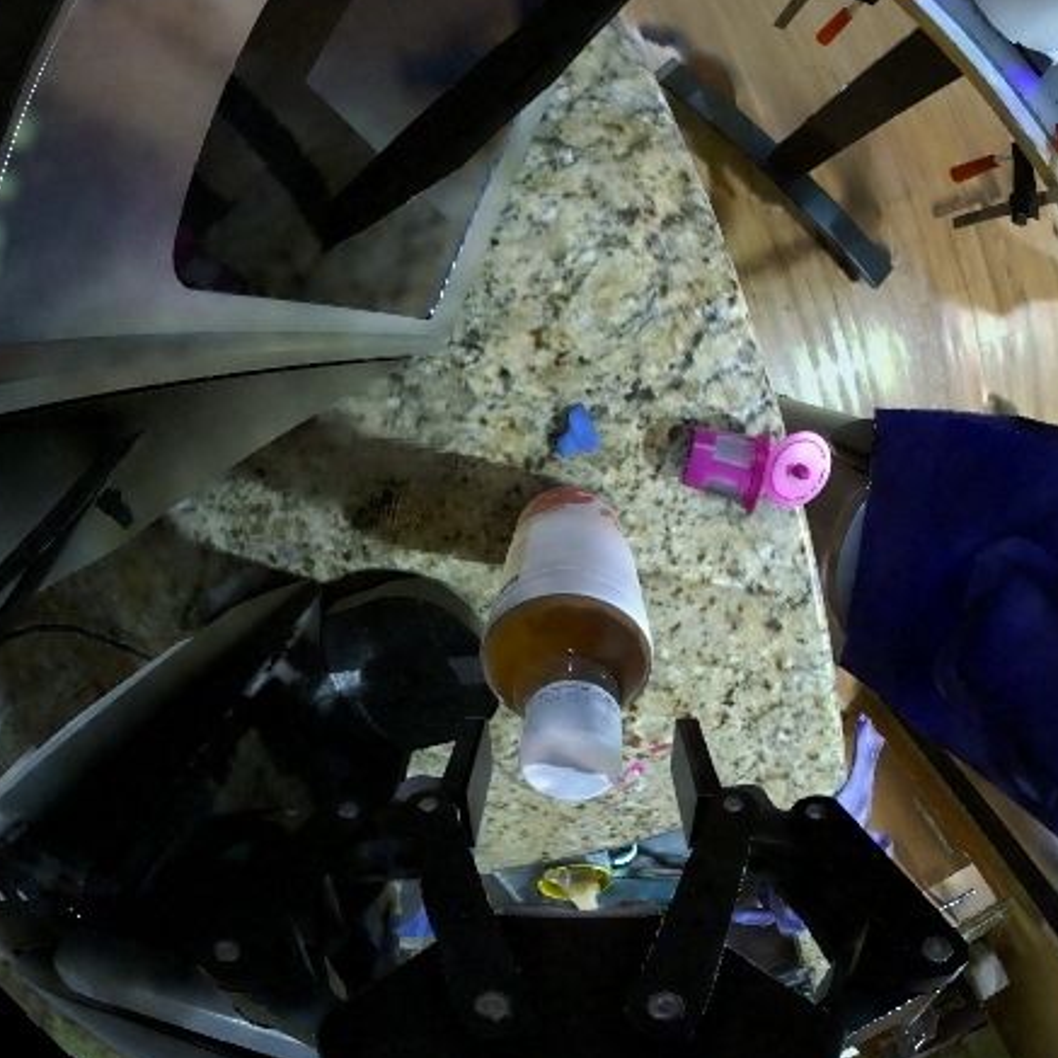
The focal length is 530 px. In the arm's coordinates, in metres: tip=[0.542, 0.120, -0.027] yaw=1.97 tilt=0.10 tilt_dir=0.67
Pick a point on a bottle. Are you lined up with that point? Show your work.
Bottle: pixel (545, 640)
Spot straight below the gripper: (579, 708)
Error right in the picture ~ -0.010 m
Error up in the picture ~ 0.022 m
Picture right, in the arm's axes = (cos(yaw), sin(yaw)) = (cos(1.97), sin(1.97)) = (-0.389, 0.921)
Picture up, in the arm's axes = (-sin(yaw), cos(yaw)) = (-0.921, -0.389)
Move = error right * picture right + error up * picture up = -0.010 * (-0.389, 0.921) + 0.022 * (-0.921, -0.389) = (-0.016, -0.018) m
Goal = tip + move = (0.542, 0.120) + (-0.016, -0.018) = (0.526, 0.102) m
Length of the move = sqrt((-0.016)**2 + (-0.018)**2) = 0.024 m
Lined up (within 0.02 m)? 0.024 >= 0.02, so no
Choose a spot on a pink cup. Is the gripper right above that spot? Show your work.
Pink cup: pixel (797, 478)
Spot straight below the gripper: (579, 708)
Error right in the picture ~ 0.143 m
Error up in the picture ~ 0.037 m
Picture right, in the arm's axes = (cos(yaw), sin(yaw)) = (cos(1.97), sin(1.97)) = (-0.389, 0.921)
Picture up, in the arm's axes = (-sin(yaw), cos(yaw)) = (-0.921, -0.389)
Move = error right * picture right + error up * picture up = 0.143 * (-0.389, 0.921) + 0.037 * (-0.921, -0.389) = (-0.090, 0.117) m
Goal = tip + move = (0.542, 0.120) + (-0.090, 0.117) = (0.452, 0.237) m
Length of the move = sqrt((-0.090)**2 + 0.117**2) = 0.148 m
Lined up (within 0.02 m)? 0.148 >= 0.02, so no
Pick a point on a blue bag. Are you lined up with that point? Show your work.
Blue bag: pixel (969, 531)
Spot straight below the gripper: (579, 708)
Error right in the picture ~ 0.348 m
Error up in the picture ~ -0.022 m (measured in the arm's xy plane; from this camera angle, the point appears above the landing spot)
Picture right, in the arm's axes = (cos(yaw), sin(yaw)) = (cos(1.97), sin(1.97)) = (-0.389, 0.921)
Picture up, in the arm's axes = (-sin(yaw), cos(yaw)) = (-0.921, -0.389)
Move = error right * picture right + error up * picture up = 0.348 * (-0.389, 0.921) + (-0.022) * (-0.921, -0.389) = (-0.115, 0.329) m
Goal = tip + move = (0.542, 0.120) + (-0.115, 0.329) = (0.427, 0.449) m
Length of the move = sqrt((-0.115)**2 + 0.329**2) = 0.349 m
Lined up (within 0.02 m)? 0.349 >= 0.02, so no
